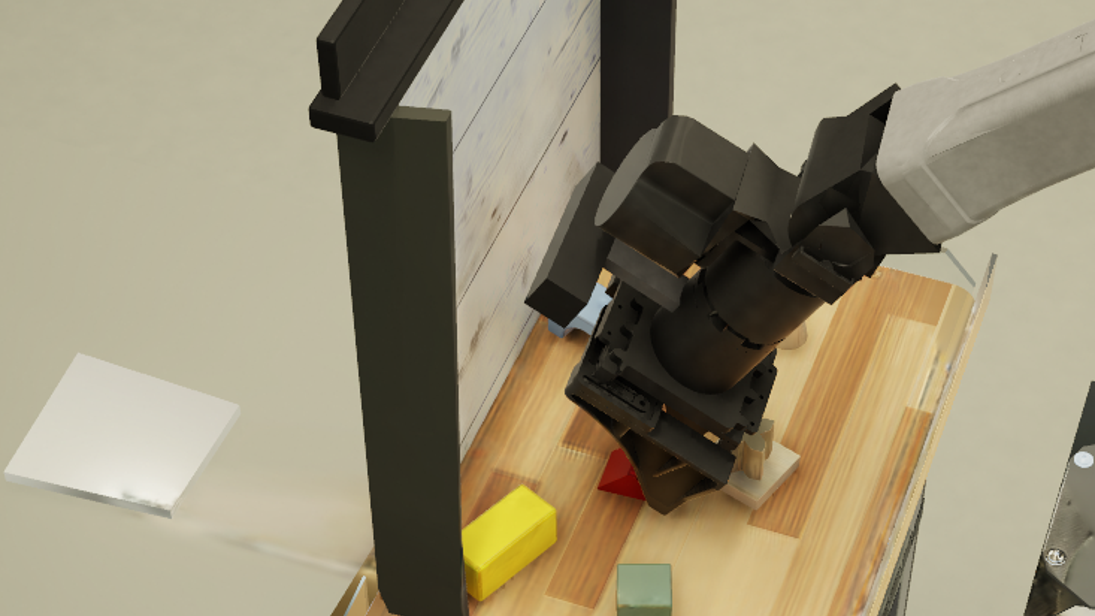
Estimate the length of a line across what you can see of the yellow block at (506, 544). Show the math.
Real size ≈ 3.8 cm
Edges: (482, 514), (524, 566)
Size in pixels = √((524 - 482)² + (566 - 514)²) = 67 px
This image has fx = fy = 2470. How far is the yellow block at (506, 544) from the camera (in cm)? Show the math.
Depth = focal length · real size / size in pixels = 2470 · 3.8 / 67 = 140.1 cm
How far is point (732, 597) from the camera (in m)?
1.35
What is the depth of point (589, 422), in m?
1.44
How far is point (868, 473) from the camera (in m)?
1.42
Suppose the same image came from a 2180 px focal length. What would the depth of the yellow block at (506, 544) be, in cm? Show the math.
Depth = focal length · real size / size in pixels = 2180 · 3.8 / 67 = 123.6 cm
